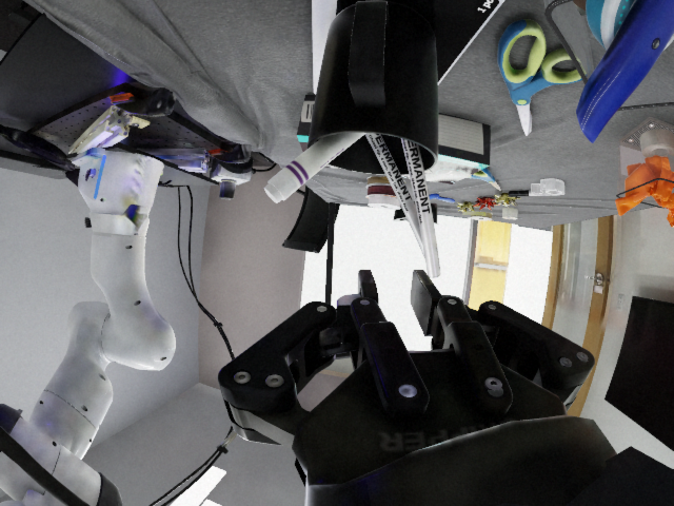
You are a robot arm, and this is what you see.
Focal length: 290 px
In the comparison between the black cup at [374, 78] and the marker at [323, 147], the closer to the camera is the black cup.
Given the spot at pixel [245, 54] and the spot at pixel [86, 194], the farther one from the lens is the spot at pixel [86, 194].
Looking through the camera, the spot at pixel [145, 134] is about 16.6 inches away.
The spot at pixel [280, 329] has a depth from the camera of 4.0 inches.
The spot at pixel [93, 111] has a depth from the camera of 11.7 inches.
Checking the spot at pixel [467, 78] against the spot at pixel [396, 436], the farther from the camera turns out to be the spot at pixel [467, 78].
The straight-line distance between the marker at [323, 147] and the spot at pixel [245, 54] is 6.8 inches.
